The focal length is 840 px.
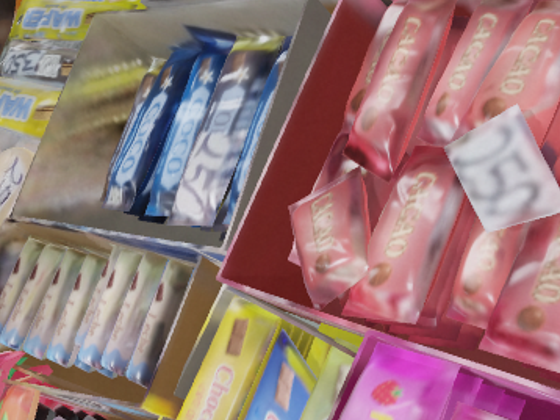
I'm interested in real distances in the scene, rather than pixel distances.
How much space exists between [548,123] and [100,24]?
0.987ft

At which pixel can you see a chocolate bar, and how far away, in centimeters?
(222, 408), 38.0 centimeters

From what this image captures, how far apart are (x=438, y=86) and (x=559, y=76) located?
0.173 feet

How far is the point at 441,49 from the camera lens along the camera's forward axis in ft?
1.15

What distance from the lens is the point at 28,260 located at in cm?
49.7

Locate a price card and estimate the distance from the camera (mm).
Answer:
(499, 159), 289 mm

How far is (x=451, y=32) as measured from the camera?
366mm

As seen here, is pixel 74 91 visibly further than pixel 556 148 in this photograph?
Yes

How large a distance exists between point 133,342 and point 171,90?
157 millimetres

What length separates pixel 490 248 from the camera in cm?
30.6

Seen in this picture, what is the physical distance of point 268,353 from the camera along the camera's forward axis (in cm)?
38.5

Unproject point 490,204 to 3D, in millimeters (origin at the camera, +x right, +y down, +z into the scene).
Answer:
(72, -2, 286)

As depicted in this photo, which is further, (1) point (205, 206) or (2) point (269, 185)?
(1) point (205, 206)

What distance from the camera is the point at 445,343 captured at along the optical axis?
36.5 centimetres

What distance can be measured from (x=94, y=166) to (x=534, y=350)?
32.1cm

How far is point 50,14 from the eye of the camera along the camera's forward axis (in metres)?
0.58

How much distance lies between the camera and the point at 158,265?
41.9cm

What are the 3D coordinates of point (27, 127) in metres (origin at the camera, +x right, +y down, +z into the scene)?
(-0.160, -0.052, 0.537)

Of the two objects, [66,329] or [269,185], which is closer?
[269,185]
